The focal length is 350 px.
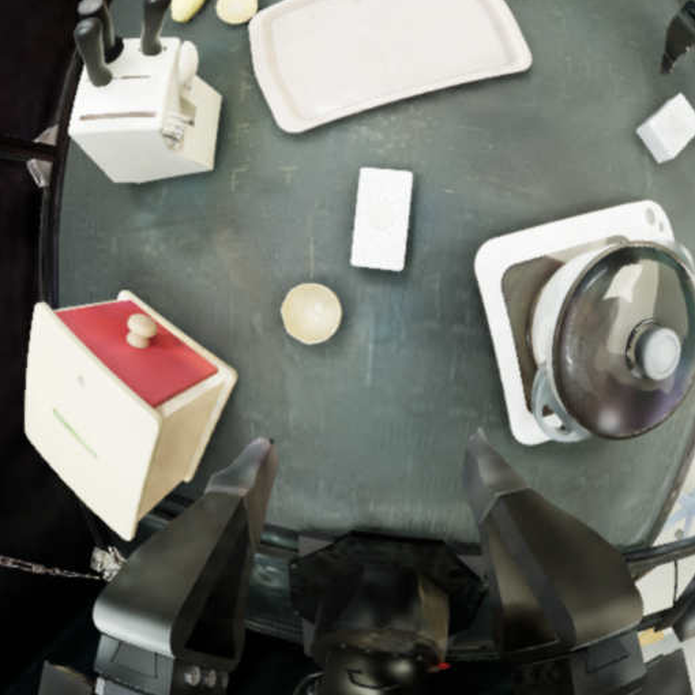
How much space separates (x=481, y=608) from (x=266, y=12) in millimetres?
661

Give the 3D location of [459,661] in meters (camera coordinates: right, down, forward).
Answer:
(0.149, 0.441, 0.339)

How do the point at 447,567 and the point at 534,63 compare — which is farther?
the point at 447,567

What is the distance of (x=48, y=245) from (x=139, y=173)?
184mm

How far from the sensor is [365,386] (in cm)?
28.0

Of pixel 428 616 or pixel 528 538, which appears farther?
pixel 428 616

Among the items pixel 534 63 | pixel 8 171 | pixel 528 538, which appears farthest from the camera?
pixel 8 171

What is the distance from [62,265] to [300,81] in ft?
1.113

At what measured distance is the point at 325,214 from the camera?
0.256 m

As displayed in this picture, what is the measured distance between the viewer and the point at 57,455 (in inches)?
8.93

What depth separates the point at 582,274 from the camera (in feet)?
0.483

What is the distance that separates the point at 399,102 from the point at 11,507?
1.975 feet

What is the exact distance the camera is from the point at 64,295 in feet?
1.072

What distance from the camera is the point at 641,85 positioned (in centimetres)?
17.4

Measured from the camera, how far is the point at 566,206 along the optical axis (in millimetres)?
221

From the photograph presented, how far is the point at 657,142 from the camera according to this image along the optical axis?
0.174 meters

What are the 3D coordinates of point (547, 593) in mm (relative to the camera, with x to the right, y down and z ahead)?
(43, 56, 57)
